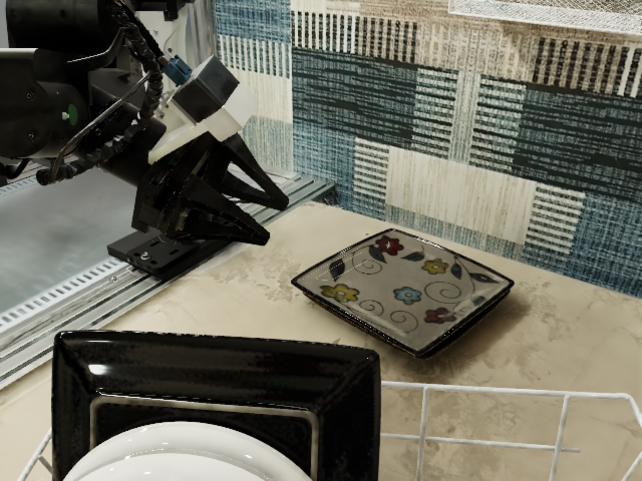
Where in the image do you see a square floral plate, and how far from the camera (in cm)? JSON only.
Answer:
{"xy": [407, 301], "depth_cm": 73.2}

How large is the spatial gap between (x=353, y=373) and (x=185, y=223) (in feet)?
0.637

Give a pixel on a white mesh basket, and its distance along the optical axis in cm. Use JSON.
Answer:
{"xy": [503, 12], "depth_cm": 70.7}

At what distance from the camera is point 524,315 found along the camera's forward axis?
74.7 centimetres

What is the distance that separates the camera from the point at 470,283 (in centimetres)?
76.7

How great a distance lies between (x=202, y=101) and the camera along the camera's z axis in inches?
15.15

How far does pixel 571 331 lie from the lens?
718 mm

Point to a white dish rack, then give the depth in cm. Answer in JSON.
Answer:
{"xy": [409, 385], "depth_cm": 47.7}

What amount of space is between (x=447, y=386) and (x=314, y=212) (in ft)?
1.861

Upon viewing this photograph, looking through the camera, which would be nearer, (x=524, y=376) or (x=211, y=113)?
(x=211, y=113)

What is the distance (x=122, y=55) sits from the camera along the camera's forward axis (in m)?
0.456

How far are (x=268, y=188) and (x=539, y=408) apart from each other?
36.9 centimetres

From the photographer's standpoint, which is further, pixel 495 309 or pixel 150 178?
pixel 495 309

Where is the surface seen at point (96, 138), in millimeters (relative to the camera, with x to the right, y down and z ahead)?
(-170, -77, 441)

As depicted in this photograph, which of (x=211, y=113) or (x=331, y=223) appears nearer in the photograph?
(x=211, y=113)

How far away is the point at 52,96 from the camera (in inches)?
14.65

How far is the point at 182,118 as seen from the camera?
1.376 feet

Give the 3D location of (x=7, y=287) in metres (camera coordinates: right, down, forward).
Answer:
(-0.437, 0.065, 0.812)

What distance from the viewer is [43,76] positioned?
0.377 m

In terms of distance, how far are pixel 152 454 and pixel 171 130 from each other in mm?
228
